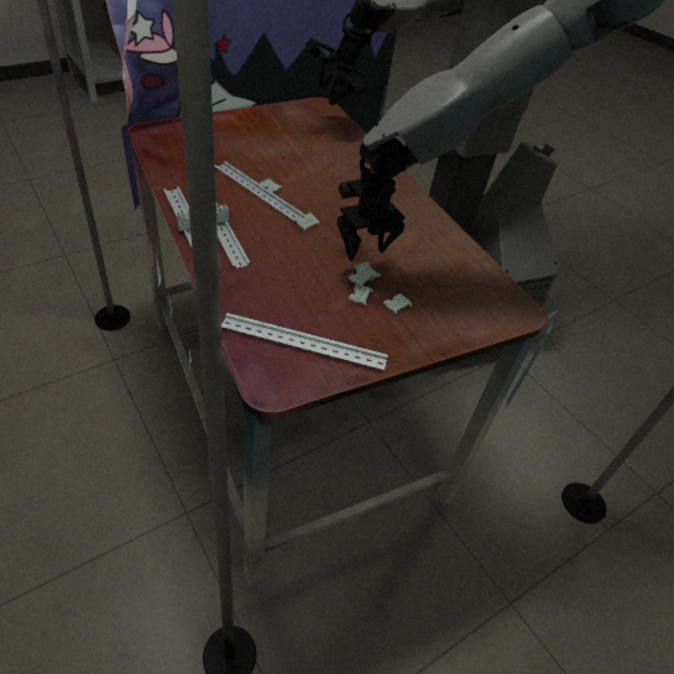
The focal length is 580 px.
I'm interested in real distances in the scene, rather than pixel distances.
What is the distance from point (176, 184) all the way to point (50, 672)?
110.8 centimetres

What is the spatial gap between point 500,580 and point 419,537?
0.714 feet

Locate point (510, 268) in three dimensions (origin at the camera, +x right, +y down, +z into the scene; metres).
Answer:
(0.531, -0.214, 1.809)

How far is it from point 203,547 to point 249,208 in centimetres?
86.6

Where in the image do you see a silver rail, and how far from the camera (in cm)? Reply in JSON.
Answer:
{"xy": [270, 329], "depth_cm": 102.2}

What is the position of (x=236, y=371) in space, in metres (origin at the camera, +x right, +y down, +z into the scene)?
(-0.166, 0.056, 0.951)

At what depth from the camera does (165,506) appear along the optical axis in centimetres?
155.6

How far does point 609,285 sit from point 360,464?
1.38 m

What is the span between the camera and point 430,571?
1.53 m

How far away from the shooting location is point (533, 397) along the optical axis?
196.1cm

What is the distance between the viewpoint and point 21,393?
173.5cm

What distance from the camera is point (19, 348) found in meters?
1.85

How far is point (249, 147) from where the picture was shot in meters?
1.44

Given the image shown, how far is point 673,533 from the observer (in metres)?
1.69

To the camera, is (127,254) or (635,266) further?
(635,266)

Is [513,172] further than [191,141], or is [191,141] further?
[513,172]

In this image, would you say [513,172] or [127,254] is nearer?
[513,172]

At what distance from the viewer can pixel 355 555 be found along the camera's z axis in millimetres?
1533
